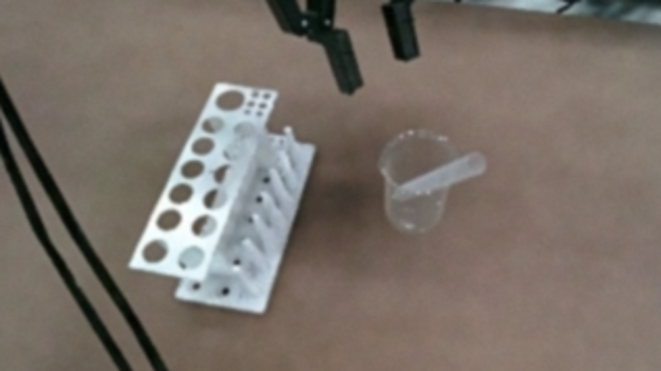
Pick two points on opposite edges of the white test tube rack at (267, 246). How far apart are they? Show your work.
True span: about 14.0 cm
Edges: (169, 177), (293, 216)
Span in pixels = sqrt((293 - 169)^2 + (216 - 177)^2) = 130 px
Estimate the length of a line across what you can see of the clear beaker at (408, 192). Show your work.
True span: about 11.4 cm
Edges: (398, 229), (426, 131)
Span in pixels = sqrt((426 - 398)^2 + (229 - 131)^2) = 102 px
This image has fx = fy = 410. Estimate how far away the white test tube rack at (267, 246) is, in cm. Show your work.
Depth = focal length * true span / span in pixels = 410 * 14.0 / 130 = 44.2 cm
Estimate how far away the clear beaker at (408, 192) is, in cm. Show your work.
Depth = focal length * true span / span in pixels = 410 * 11.4 / 102 = 45.8 cm
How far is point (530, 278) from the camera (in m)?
0.460
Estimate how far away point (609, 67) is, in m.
0.595
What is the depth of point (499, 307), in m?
0.446
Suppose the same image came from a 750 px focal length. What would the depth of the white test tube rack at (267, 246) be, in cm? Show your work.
Depth = focal length * true span / span in pixels = 750 * 14.0 / 130 = 80.8 cm
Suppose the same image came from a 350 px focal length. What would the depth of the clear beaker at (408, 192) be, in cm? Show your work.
Depth = focal length * true span / span in pixels = 350 * 11.4 / 102 = 39.1 cm
